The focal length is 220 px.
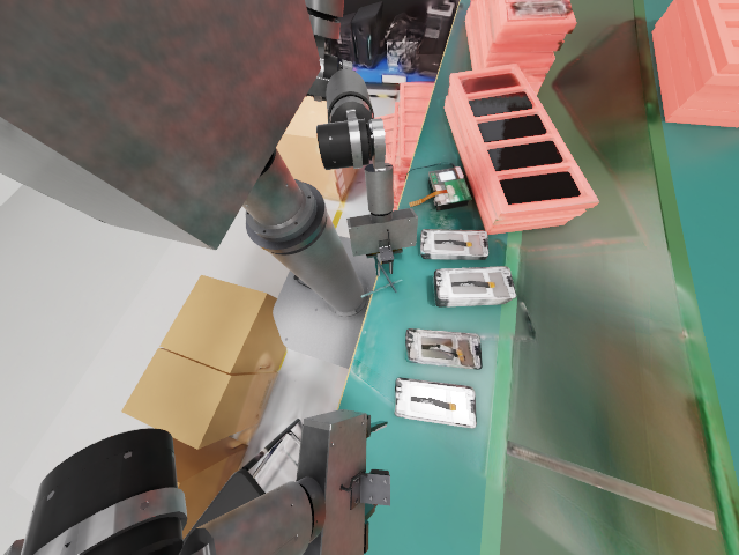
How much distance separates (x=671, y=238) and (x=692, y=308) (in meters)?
0.17

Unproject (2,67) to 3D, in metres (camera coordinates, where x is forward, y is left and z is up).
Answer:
(0.103, 0.171, 0.098)

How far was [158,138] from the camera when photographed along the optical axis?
16.3 cm

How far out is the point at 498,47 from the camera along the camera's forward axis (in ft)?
2.21

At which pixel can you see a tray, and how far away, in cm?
[730,90], 56.3 cm

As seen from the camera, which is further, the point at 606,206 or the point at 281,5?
the point at 606,206

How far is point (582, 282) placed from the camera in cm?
52.3

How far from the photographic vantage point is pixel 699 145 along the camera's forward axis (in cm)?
61.6

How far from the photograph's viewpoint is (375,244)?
0.48 metres

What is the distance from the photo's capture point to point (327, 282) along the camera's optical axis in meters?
0.61

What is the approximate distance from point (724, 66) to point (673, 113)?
10.7 cm

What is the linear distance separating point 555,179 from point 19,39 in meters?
0.75

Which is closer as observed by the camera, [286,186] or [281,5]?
[281,5]

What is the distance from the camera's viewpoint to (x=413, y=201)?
657 mm

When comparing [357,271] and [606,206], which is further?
[357,271]

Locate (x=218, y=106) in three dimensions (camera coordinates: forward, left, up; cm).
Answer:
(19.9, 13.7, 15.4)

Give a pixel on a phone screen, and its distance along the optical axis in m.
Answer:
[500, 79], 0.678 m

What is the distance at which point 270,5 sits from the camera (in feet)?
0.74

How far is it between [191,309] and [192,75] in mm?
1143
